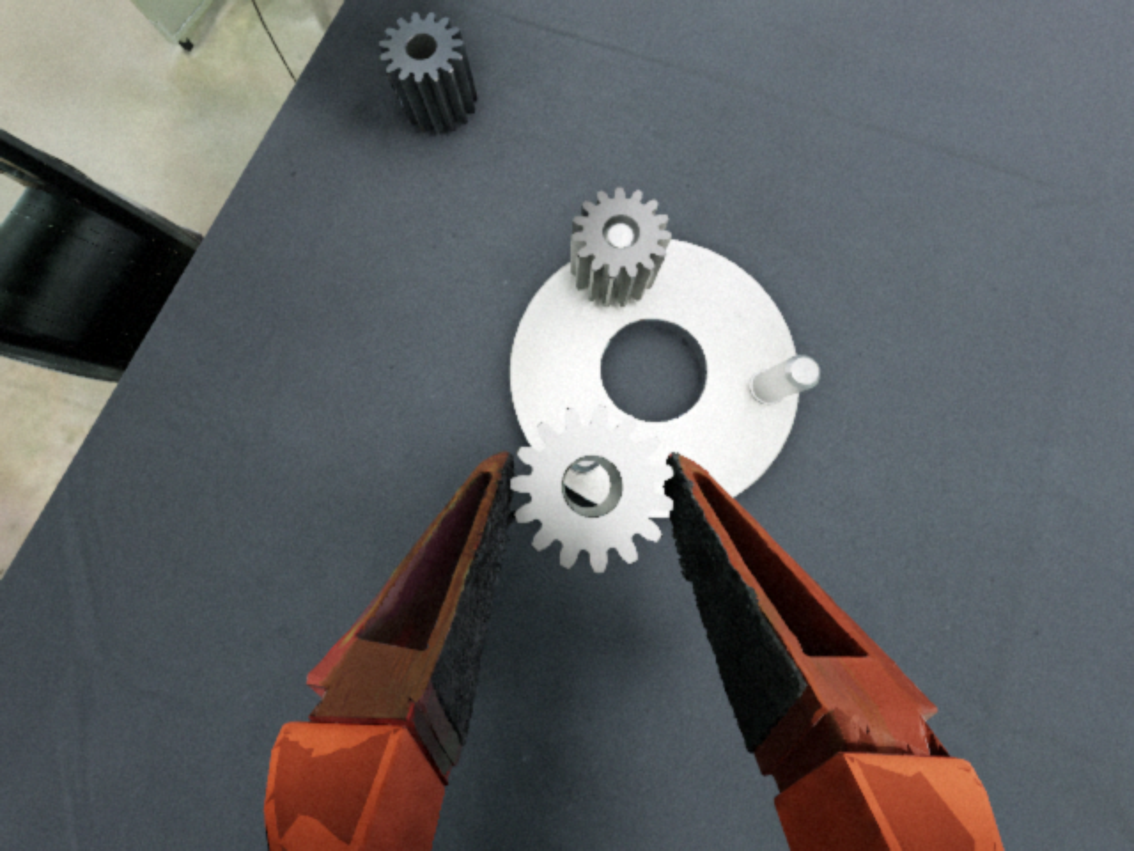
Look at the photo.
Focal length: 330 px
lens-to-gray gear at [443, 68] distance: 16 cm
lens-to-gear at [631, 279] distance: 14 cm
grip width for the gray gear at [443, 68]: 4 cm
